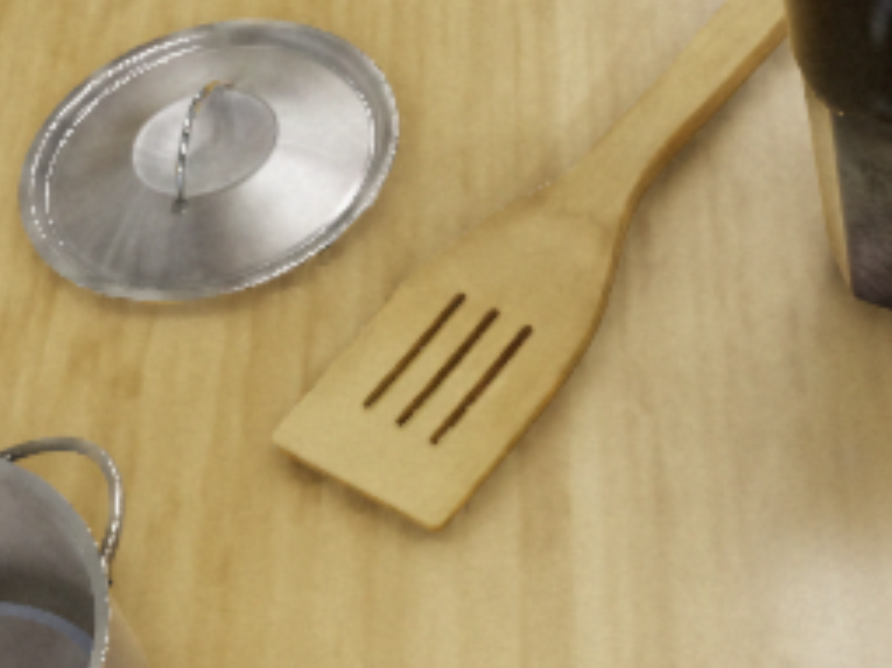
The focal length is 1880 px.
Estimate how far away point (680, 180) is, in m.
0.552
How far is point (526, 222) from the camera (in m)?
0.538
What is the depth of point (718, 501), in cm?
48.1
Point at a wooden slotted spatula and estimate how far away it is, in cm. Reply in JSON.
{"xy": [505, 354], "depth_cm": 51.6}
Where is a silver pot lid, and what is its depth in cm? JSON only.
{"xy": [208, 159], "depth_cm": 58.8}
